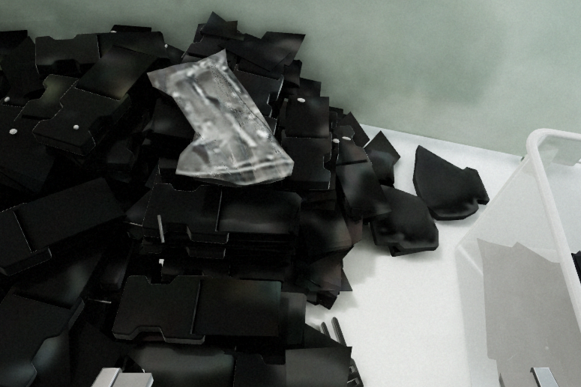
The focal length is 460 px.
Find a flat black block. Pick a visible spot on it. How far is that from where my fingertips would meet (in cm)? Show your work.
Where the fingertips would meet: at (329, 342), depth ≈ 12.7 cm
Flat black block: at (84, 100), depth ≈ 36.4 cm
Forward = object depth - fingertip depth = 36.4 - 12.7 = 23.7 cm
Right of the fingertips ≈ -20.4 cm
Down from the fingertips ≈ -8.2 cm
Straight-line distance = sqrt(forward^2 + right^2 + down^2) = sqrt(23.7^2 + (-20.4)^2 + (-8.2)^2) = 32.3 cm
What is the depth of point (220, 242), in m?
0.340
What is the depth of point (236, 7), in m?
0.459
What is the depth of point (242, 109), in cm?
36.6
